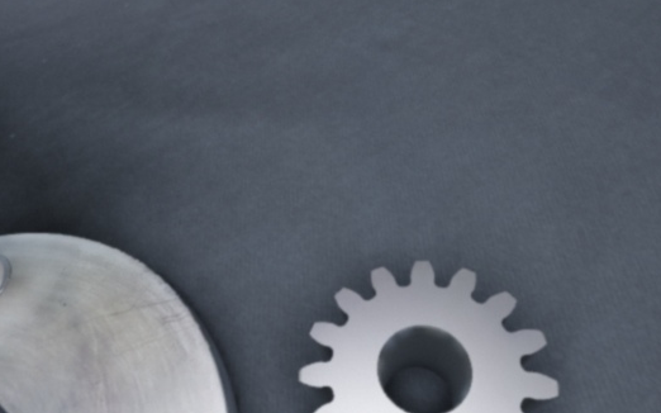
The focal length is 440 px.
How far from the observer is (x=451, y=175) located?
0.126 meters

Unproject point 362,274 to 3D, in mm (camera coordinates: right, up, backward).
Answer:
(8, -18, -110)

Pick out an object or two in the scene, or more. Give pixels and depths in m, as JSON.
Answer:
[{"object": "metal gear", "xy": [479, 412], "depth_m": 0.064}]

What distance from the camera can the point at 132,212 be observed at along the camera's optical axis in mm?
132

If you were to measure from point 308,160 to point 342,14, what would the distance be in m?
0.073

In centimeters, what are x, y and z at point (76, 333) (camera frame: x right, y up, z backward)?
(-6.0, -3.1, -10.1)

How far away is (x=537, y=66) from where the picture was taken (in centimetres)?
14.8

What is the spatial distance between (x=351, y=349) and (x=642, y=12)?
0.159m

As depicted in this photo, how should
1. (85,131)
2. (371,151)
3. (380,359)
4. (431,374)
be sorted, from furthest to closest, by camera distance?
(85,131) > (371,151) > (431,374) > (380,359)

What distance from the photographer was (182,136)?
15.0 centimetres

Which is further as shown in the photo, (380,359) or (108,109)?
(108,109)

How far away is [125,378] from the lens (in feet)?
0.303

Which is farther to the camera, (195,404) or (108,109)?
(108,109)

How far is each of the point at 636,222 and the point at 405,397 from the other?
2.88 inches

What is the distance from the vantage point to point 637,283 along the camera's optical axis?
0.100 metres

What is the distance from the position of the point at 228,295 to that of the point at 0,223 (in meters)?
0.082

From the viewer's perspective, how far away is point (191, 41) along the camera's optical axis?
18.2cm

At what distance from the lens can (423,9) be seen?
0.175 m
